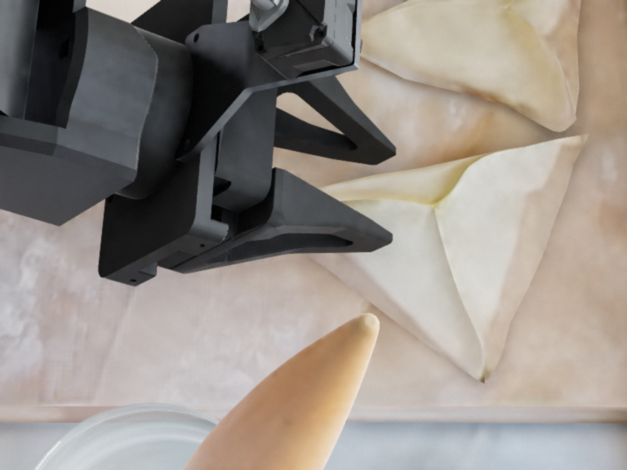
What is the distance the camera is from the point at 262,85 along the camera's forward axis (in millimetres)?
523

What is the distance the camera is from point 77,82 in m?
0.525

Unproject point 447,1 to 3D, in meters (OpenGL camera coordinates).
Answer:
(0.054, 0.094, -0.666)

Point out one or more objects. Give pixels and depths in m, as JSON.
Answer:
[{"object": "triangular dough pastry", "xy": [488, 241], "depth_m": 0.637}, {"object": "wooden rolling pin", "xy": [319, 405], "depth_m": 0.339}]

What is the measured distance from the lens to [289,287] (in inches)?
25.43

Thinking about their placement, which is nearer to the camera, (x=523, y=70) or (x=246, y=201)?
(x=246, y=201)

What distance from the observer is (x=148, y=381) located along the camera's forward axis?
24.89 inches

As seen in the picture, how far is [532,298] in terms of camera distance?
0.638m

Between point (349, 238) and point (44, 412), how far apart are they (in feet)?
0.450

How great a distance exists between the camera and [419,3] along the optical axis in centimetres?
67.0

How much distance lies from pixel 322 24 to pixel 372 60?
0.191 meters

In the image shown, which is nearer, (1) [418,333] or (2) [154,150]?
(2) [154,150]

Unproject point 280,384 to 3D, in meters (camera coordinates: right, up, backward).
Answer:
(-0.007, -0.031, -0.348)

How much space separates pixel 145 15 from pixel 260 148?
3.29 inches

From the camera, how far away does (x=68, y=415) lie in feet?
2.096

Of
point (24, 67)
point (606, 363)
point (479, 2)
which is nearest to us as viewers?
point (24, 67)

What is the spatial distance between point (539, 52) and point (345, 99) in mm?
94

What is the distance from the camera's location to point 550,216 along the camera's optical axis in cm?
65.0
